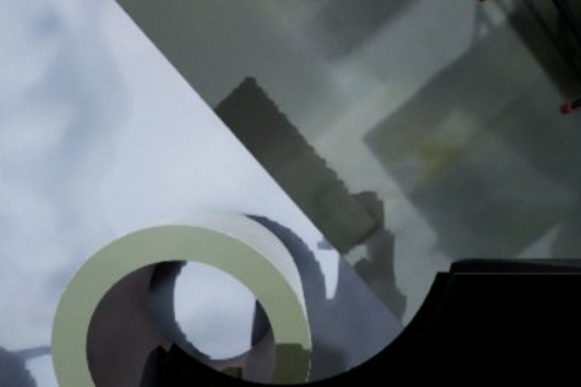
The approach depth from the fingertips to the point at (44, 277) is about 5.7cm.
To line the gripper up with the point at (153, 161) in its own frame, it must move 6.5cm up.
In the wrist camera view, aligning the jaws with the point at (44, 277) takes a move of 14.4cm to the left and 0.0cm up.
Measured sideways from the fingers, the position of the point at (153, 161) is 7.7cm to the left.
